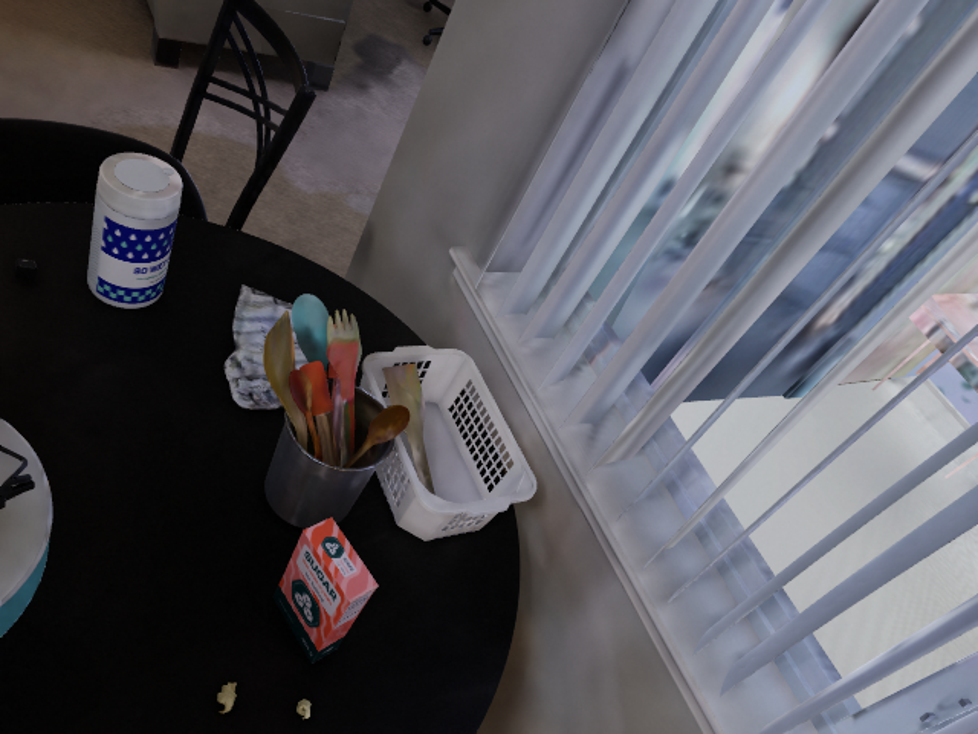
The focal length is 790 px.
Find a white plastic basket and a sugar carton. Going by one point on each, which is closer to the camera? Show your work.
White plastic basket: at (425, 522), depth ≈ 110.1 cm
Sugar carton: at (335, 591), depth ≈ 85.7 cm
Comparison: 85.7 < 110.1
Closer: sugar carton
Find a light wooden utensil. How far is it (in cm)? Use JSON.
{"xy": [275, 373], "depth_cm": 93.5}
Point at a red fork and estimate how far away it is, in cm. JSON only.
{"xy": [340, 354], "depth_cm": 100.7}
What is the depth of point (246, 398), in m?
1.14
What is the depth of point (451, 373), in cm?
128.2
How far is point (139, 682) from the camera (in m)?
0.86
